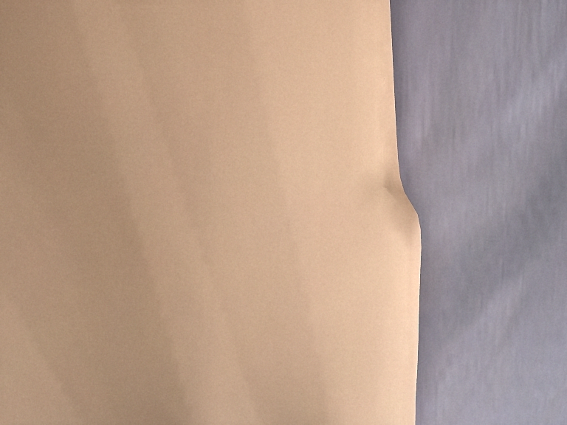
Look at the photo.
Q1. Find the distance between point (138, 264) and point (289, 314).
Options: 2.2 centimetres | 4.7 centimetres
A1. 2.2 centimetres

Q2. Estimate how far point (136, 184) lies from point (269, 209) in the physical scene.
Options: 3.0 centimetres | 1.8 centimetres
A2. 1.8 centimetres

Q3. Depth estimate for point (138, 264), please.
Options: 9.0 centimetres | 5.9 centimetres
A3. 9.0 centimetres

